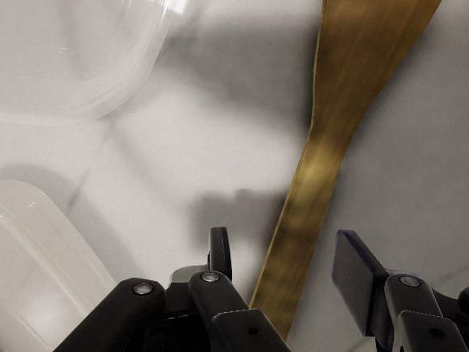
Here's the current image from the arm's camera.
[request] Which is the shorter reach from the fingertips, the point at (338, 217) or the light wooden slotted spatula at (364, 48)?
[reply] the point at (338, 217)
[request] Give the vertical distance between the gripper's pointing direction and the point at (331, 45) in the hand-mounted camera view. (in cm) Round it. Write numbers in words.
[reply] up seven centimetres
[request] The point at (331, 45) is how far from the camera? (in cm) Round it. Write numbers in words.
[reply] twenty centimetres
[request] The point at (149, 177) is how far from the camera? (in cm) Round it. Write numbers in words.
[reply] twenty-three centimetres
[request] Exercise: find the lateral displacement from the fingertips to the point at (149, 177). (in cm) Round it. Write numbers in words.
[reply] left six centimetres
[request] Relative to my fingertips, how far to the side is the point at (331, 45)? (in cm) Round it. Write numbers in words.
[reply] right three centimetres
